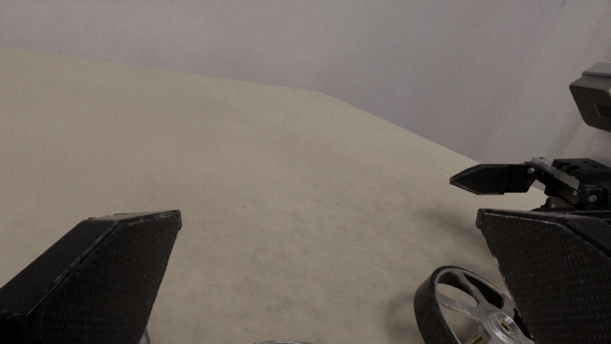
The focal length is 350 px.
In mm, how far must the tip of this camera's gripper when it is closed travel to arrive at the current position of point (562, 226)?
53

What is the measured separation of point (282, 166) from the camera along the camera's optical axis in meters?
0.39

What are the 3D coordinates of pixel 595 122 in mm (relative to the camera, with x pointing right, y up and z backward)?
(225, 39, -275)

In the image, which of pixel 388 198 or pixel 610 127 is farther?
pixel 388 198

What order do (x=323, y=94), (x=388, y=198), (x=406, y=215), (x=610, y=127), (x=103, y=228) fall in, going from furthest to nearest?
1. (x=323, y=94)
2. (x=388, y=198)
3. (x=406, y=215)
4. (x=610, y=127)
5. (x=103, y=228)

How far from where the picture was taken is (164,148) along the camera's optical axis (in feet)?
1.15

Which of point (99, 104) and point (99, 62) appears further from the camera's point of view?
point (99, 62)

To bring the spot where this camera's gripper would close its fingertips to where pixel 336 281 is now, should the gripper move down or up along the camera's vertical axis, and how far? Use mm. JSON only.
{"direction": "down", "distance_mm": 58}

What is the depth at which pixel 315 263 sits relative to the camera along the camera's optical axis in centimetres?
24.4

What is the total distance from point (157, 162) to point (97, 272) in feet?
0.92

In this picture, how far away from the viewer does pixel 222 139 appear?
41.9cm

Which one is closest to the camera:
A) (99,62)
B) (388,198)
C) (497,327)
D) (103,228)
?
(103,228)

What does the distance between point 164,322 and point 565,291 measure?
0.529 ft

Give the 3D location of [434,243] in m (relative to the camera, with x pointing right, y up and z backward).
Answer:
(0.118, -0.065, -0.322)

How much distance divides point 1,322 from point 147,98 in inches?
19.47

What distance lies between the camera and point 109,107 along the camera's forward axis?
41.6cm

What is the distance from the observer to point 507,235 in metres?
0.08

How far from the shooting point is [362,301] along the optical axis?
22.0cm

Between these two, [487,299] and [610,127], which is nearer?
[487,299]

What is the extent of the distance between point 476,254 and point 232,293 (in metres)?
0.23

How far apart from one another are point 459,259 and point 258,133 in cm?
29.3

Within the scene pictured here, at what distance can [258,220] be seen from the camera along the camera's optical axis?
10.79 inches

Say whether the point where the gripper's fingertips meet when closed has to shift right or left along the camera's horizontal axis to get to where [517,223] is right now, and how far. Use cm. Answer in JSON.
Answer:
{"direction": "right", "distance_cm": 4.1}

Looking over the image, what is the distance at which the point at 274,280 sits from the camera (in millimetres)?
216

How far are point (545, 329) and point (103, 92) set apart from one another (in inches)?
20.29

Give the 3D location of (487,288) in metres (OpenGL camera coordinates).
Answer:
(0.115, -0.074, -0.224)

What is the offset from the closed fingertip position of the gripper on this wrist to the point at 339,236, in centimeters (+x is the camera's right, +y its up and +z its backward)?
(2.1, -3.9, -18.7)
